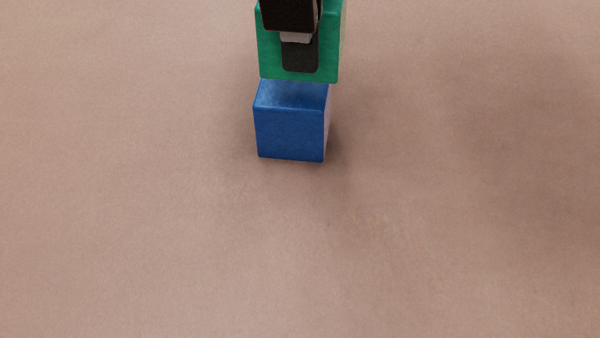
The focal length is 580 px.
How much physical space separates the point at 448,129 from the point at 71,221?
279mm

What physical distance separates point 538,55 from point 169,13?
0.339 meters

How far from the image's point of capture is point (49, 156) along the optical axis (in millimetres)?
429

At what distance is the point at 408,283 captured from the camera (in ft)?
1.152

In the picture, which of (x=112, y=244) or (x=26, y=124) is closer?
(x=112, y=244)

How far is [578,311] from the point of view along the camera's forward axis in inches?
13.25

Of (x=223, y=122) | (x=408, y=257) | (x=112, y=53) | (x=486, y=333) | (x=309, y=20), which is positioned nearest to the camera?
(x=309, y=20)

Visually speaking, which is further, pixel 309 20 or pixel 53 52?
pixel 53 52

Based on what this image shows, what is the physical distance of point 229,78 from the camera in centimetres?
48.5

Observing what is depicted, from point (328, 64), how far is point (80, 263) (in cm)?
20.0

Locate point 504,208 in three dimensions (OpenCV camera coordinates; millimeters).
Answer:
(137, 26, 388)

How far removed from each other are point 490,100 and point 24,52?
1.325ft

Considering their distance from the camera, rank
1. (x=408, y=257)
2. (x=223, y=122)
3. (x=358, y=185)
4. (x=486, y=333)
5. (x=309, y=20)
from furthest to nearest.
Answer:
1. (x=223, y=122)
2. (x=358, y=185)
3. (x=408, y=257)
4. (x=486, y=333)
5. (x=309, y=20)

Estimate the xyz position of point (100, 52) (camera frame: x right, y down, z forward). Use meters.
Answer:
(-0.177, -0.104, 0.513)

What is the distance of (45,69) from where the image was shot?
498 mm

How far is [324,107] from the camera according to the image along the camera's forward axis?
38.4 centimetres

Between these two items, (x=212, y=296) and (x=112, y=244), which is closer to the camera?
(x=212, y=296)

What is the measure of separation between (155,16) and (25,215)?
240mm

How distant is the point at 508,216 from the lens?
383 mm

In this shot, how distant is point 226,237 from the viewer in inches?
14.84

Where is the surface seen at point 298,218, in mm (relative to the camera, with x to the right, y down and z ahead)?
(-1, 33, 386)

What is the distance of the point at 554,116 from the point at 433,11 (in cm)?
16.2

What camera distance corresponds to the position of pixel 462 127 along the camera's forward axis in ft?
1.445
